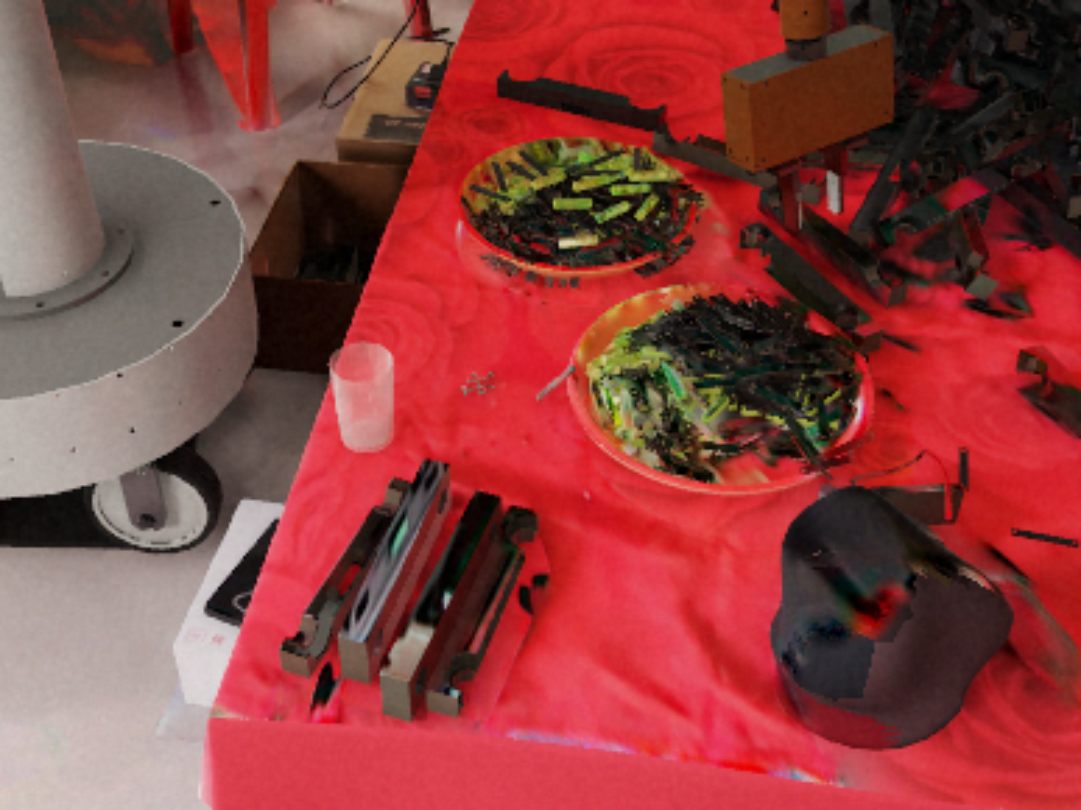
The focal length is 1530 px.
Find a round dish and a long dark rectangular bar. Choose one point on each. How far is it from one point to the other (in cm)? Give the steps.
Round dish: at (643, 375), depth: about 133.9 cm
Long dark rectangular bar: at (425, 646), depth: about 109.7 cm
Offset across the image: about 27.4 cm
Depth offset = 133.9 - 109.7 = 24.2 cm
Distance = sqrt(offset across the image^2 + depth offset^2) = sqrt(27.4^2 + 24.2^2) = 36.6 cm
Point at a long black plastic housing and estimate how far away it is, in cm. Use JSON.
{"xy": [574, 99], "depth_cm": 172.1}
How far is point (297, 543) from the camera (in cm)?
124.0
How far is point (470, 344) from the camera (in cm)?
142.8
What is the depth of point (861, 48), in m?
1.355
